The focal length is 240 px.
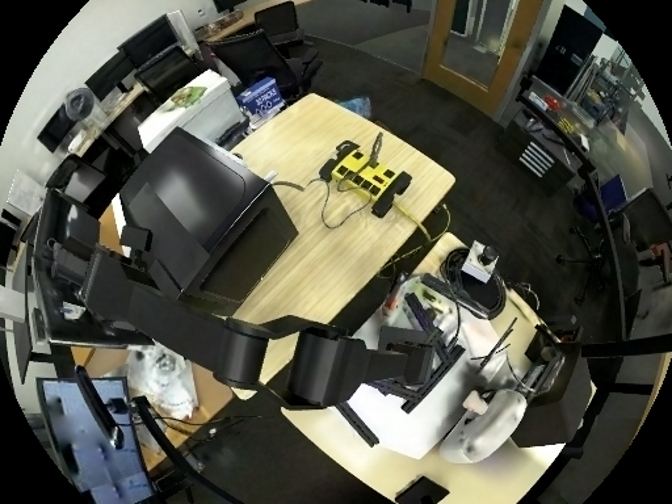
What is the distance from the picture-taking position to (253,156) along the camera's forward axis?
0.777 m

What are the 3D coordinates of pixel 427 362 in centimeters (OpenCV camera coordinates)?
(18.2, 22.1, 42.6)

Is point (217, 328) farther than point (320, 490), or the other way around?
point (320, 490)

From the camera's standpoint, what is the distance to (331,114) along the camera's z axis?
81.2cm

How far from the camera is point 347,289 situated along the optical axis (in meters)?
0.606

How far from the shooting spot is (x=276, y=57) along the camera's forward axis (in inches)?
45.94

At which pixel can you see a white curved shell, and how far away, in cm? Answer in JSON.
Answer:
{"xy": [474, 440], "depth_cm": 34.1}

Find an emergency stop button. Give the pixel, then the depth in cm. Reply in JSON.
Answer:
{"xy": [478, 269], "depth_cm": 50.5}

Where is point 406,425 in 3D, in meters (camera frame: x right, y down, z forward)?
(0.175, 0.434, 0.479)

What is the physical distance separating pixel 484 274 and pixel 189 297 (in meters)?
0.637

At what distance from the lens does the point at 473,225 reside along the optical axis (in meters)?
1.478

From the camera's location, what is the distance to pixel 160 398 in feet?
1.988

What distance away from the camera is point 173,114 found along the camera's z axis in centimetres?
68.9

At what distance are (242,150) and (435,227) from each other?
1.236 m

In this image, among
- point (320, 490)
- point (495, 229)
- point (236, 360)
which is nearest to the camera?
point (236, 360)

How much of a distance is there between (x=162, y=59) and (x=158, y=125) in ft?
4.219

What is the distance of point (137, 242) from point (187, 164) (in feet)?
0.774

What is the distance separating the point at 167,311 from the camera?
6.39 inches

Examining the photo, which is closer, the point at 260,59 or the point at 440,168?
the point at 440,168
